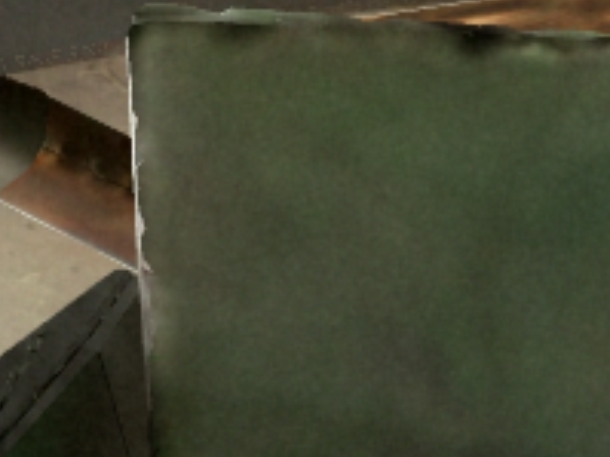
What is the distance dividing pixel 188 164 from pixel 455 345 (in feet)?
0.06

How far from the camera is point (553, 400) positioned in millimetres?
130

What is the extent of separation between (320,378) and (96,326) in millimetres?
16

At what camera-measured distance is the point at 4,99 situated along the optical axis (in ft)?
1.05

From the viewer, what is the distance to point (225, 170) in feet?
0.42

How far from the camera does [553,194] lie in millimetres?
131

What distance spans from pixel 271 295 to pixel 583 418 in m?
0.02

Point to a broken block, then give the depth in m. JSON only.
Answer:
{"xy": [479, 299], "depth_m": 0.130}

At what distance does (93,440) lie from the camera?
13.1 cm

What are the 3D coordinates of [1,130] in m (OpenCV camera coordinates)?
(-0.044, -0.014, 0.318)

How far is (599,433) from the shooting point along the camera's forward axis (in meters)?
0.13

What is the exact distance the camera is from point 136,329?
14.3 cm

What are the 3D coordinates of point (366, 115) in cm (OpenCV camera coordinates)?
(0.4, -0.7, 12.9)

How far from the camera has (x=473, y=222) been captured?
5.11 inches
